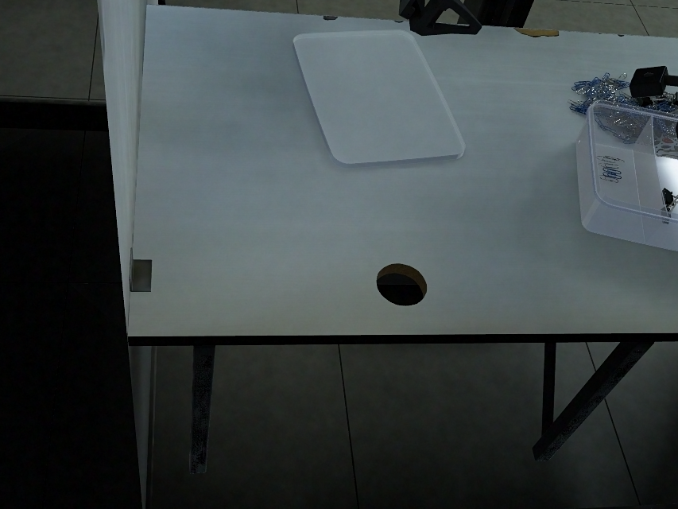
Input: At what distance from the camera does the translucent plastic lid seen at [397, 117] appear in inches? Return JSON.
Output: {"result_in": 46.4}
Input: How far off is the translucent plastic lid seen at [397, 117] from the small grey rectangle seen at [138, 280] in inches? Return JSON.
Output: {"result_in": 18.0}
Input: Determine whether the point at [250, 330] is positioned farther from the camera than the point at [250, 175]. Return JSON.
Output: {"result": false}
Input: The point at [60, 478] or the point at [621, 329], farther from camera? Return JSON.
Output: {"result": "point at [60, 478]"}
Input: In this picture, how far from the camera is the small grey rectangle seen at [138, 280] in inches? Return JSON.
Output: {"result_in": 37.3}
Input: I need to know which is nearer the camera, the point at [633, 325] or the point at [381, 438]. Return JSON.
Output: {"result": "point at [633, 325]"}
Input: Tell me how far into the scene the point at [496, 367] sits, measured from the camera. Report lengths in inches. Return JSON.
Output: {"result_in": 72.9}
